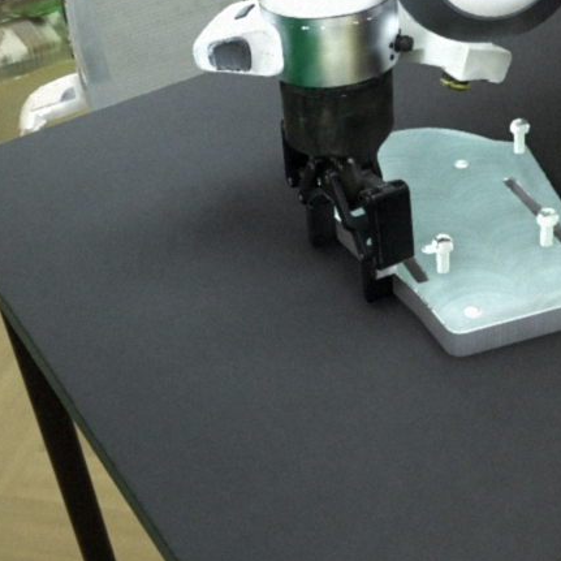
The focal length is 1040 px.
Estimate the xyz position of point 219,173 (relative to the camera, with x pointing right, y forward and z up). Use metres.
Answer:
(-0.054, 0.927, 0.095)

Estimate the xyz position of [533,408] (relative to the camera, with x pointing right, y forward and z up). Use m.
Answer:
(0.157, 0.651, -0.080)

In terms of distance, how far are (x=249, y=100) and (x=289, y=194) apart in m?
0.189

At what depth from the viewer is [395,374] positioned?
0.689 metres

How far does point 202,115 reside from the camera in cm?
102.3

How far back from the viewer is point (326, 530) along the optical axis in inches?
23.18

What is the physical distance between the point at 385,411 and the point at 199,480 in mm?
126

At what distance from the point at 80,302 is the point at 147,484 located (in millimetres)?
206

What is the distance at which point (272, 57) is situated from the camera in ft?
2.155

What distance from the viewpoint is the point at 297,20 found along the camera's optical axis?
63.1 cm

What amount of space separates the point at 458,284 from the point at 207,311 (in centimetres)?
18.3

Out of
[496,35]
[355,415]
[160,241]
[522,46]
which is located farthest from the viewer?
[522,46]

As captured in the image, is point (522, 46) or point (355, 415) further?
point (522, 46)

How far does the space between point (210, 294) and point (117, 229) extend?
0.132m

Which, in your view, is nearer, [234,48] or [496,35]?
[496,35]

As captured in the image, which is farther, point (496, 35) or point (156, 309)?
point (156, 309)

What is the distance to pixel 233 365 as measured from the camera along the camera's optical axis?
2.340ft

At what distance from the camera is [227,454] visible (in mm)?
645

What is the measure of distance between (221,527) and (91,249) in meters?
0.325

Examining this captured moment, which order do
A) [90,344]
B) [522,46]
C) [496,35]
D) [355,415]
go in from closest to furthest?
[496,35]
[355,415]
[90,344]
[522,46]

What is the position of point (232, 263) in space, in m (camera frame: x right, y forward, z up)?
(-0.038, 0.812, 0.013)

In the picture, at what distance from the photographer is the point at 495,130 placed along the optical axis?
3.076ft

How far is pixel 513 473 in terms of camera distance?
609 mm
